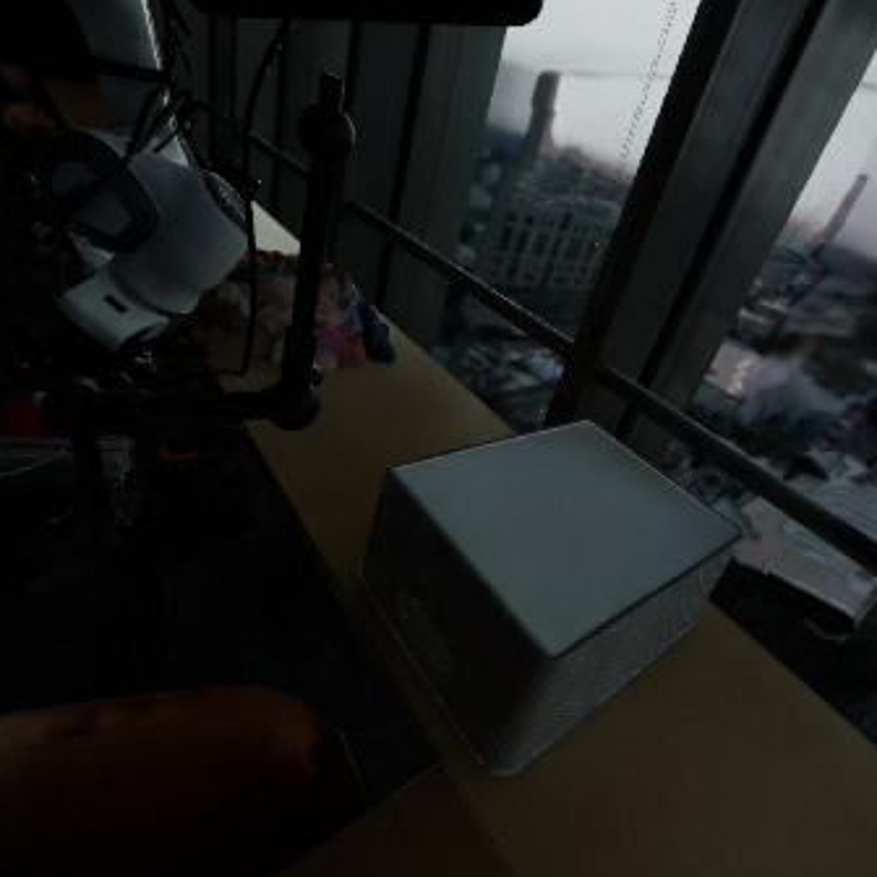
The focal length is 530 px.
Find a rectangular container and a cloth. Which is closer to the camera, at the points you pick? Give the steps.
Rectangular container: pixel (538, 627), depth: about 44.6 cm
Cloth: pixel (371, 340), depth: about 111.9 cm
Comparison: 44.6 < 111.9
Closer to the camera: rectangular container
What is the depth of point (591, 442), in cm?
74.1
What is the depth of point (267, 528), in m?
1.623
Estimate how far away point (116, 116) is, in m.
0.565
